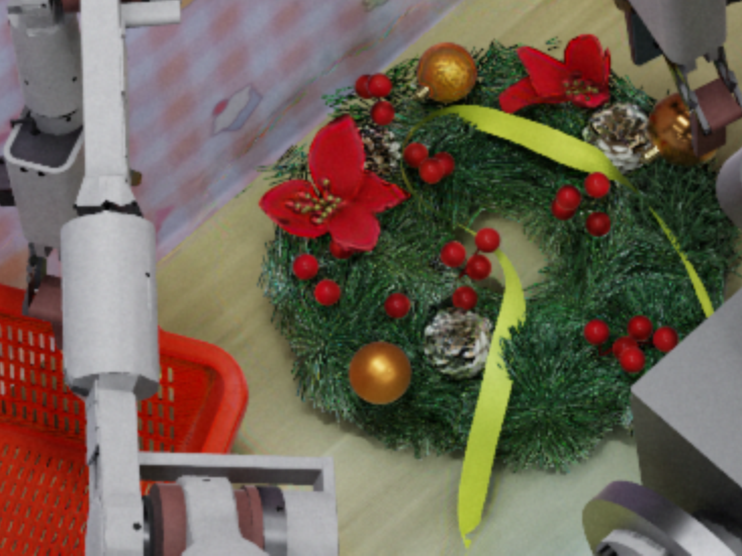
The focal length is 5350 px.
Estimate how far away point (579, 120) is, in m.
3.407
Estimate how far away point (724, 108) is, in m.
3.261
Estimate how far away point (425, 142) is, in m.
3.411
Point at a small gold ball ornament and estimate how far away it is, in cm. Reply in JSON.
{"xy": [375, 362], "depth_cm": 331.8}
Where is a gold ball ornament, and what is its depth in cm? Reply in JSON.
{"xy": [451, 71], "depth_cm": 339.3}
